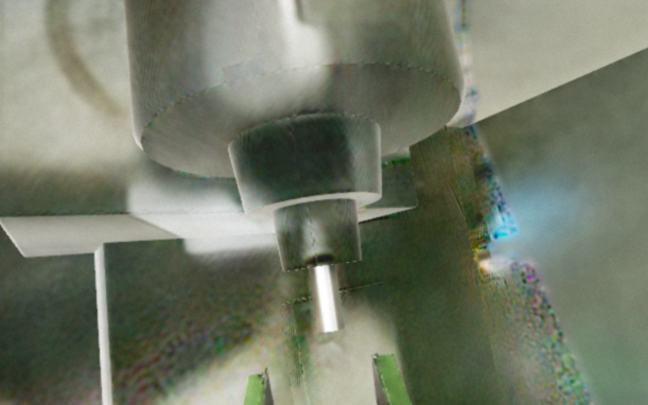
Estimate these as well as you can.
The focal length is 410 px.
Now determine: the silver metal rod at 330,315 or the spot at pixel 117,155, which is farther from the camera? the spot at pixel 117,155
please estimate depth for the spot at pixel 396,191 36.5cm
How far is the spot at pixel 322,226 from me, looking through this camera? 19.1cm
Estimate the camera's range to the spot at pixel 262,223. 36.1cm
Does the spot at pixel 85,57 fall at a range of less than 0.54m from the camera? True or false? true
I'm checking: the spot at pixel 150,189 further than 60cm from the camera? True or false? false
